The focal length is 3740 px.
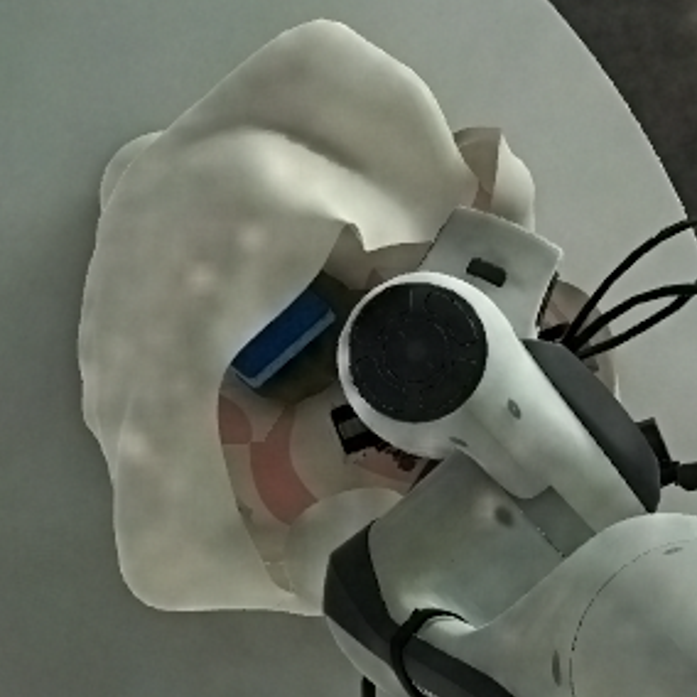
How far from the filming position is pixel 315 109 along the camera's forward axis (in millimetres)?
2047

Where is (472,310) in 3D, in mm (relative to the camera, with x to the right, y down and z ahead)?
(60, -18, 1810)

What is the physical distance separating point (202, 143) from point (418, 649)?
41.7cm

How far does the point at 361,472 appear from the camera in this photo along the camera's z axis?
7.154 feet

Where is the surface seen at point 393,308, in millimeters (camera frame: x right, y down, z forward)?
(22, -20, 1816)

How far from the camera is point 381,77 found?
204.0 cm

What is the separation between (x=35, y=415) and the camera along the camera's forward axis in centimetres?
219.3

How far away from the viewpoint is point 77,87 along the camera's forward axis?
7.305 ft

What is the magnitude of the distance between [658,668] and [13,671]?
0.712m

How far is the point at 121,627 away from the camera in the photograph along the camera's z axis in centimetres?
217.2

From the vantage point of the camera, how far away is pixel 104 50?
2.231 m

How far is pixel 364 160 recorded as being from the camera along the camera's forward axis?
2048 millimetres

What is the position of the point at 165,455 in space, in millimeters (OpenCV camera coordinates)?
(-97, 56, 1973)

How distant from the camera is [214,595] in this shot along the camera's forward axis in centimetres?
200.5

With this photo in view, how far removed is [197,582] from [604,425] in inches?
10.80
